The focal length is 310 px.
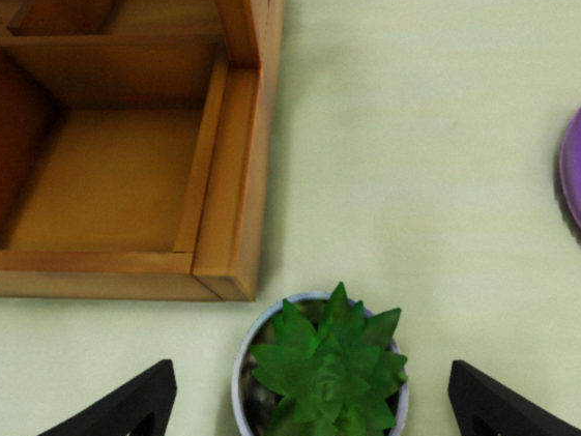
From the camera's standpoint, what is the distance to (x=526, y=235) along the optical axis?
0.159 m

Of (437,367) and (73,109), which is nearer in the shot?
(437,367)

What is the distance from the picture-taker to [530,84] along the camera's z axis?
0.678ft

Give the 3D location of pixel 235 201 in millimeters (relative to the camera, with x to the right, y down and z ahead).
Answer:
(-21, -6, 123)

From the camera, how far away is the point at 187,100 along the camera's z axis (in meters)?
0.199

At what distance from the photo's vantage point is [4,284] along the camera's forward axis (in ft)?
0.435

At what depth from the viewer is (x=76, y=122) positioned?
0.206 metres

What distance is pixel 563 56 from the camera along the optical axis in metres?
0.217

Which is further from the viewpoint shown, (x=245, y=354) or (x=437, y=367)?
(x=437, y=367)

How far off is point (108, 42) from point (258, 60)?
83 mm

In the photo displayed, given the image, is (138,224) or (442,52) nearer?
(138,224)

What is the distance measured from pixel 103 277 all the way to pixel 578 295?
20.8 centimetres

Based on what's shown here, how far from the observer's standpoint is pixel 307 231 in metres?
0.168

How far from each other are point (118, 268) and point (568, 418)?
0.185m

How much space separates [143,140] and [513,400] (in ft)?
0.689

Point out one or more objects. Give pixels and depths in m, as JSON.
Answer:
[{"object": "succulent", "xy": [347, 362], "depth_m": 0.092}]

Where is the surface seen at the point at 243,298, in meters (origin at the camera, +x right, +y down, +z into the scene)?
(-0.021, 0.037, 0.145)

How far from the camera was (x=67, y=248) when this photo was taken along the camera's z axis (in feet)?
0.546
